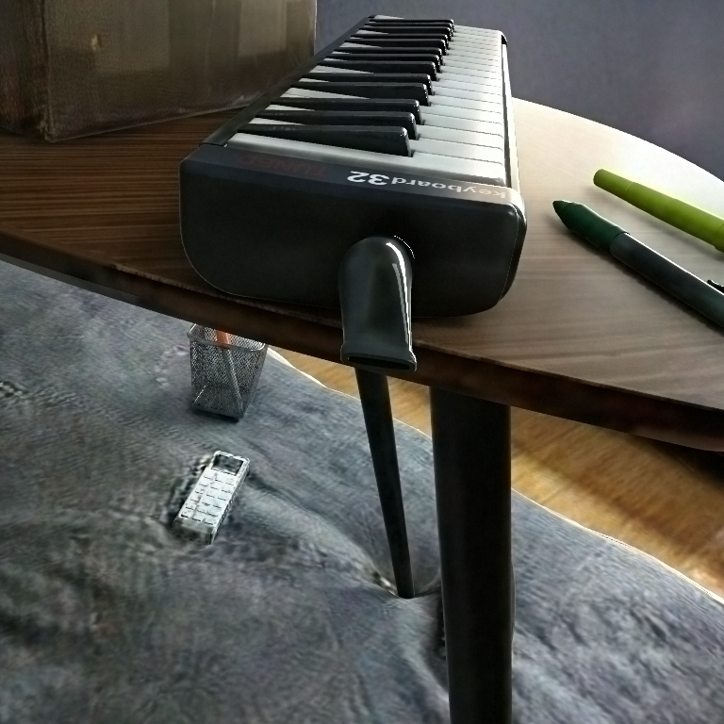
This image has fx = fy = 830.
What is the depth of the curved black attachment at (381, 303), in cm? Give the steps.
Real size ≈ 1.6 cm
Edges: (340, 305), (410, 303)
Size in pixels = √((410 - 340)² + (305 - 303)²) = 70 px
Depth = focal length · real size / size in pixels = 830 · 1.6 / 70 = 19.0 cm
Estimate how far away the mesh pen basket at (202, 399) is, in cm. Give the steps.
Real size ≈ 9.1 cm
Edges: (190, 364), (257, 383)
Size in pixels = √((257 - 190)² + (383 - 364)²) = 70 px
Depth = focal length · real size / size in pixels = 830 · 9.1 / 70 = 107.9 cm
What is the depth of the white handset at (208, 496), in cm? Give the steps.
Real size ≈ 4.6 cm
Edges: (193, 488), (229, 507)
Size in pixels = √((229 - 193)² + (507 - 488)²) = 41 px
Depth = focal length · real size / size in pixels = 830 · 4.6 / 41 = 93.1 cm
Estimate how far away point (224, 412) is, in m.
1.08
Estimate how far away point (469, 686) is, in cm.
34.7
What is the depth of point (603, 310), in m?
0.27
